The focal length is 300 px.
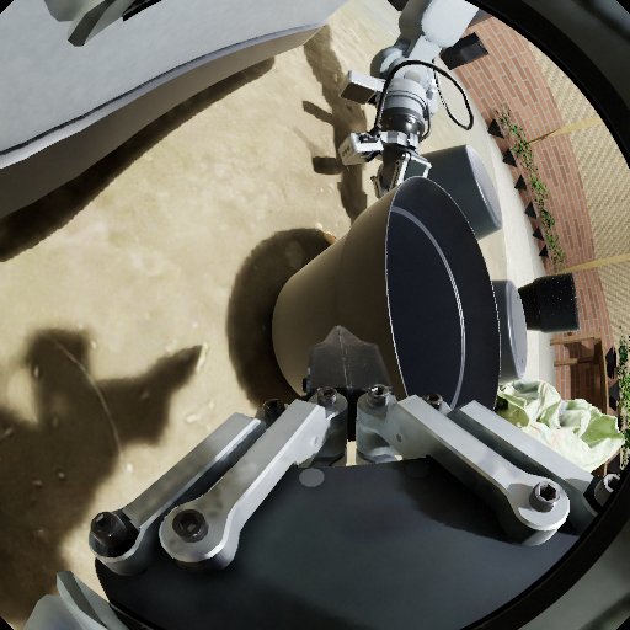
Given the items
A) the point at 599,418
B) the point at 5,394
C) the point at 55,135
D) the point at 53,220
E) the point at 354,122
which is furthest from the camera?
the point at 599,418

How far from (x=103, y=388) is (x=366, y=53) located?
0.91m

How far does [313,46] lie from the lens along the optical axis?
0.42 m

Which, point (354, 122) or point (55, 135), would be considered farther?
point (354, 122)

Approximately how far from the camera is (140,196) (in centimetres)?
21.3

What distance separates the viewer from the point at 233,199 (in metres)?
0.28

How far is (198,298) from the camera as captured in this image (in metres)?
0.24

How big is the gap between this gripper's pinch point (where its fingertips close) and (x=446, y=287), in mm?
223

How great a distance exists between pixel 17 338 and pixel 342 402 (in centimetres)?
22.4

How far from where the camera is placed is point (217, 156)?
0.27 m

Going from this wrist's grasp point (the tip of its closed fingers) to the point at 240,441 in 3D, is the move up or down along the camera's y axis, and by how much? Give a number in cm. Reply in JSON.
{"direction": "down", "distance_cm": 1.7}

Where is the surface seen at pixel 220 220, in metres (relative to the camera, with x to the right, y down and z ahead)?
(-0.088, -0.088, 0.263)

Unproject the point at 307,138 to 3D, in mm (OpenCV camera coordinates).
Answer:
(-11, -242, 363)

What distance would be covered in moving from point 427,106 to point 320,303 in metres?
0.35

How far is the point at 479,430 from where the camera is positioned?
4.9 cm

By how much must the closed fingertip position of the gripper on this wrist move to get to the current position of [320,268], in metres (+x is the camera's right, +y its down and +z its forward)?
(-0.007, -0.041, 0.081)

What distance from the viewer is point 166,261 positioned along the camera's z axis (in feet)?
0.74

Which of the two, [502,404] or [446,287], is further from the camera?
[502,404]

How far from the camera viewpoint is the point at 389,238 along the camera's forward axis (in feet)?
0.96

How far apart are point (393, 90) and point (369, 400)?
0.41 meters

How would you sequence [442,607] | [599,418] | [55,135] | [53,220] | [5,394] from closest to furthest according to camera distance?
[442,607]
[55,135]
[5,394]
[53,220]
[599,418]

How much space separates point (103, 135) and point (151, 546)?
0.564ft

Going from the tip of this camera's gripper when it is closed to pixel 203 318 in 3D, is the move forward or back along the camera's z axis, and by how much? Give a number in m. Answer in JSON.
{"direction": "forward", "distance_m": 0.099}

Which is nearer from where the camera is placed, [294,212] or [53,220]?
[53,220]

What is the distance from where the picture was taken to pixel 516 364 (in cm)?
34.4

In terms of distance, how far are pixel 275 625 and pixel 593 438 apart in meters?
0.97

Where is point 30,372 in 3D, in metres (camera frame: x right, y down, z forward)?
(-0.198, 0.040, 0.140)
